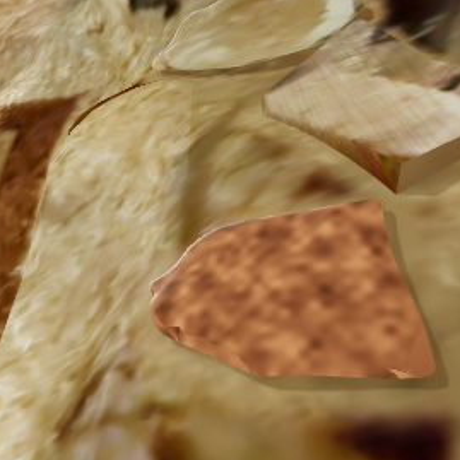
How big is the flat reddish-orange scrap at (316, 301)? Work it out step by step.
Actual size ≈ 14.6 cm
Edge pixels: (159, 330), (406, 285)
Size in pixels = √((406 - 159)² + (330 - 285)²) = 251 px
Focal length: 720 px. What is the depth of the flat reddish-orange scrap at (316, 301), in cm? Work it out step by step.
Distance = focal length × actual size / size in pixels = 720 × 14.6 / 251 = 41.9 cm
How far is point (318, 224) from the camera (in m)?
0.44
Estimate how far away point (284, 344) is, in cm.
39.1
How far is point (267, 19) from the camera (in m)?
0.80
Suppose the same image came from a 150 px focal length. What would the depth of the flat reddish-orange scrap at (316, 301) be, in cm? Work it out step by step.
Distance = focal length × actual size / size in pixels = 150 × 14.6 / 251 = 8.7 cm
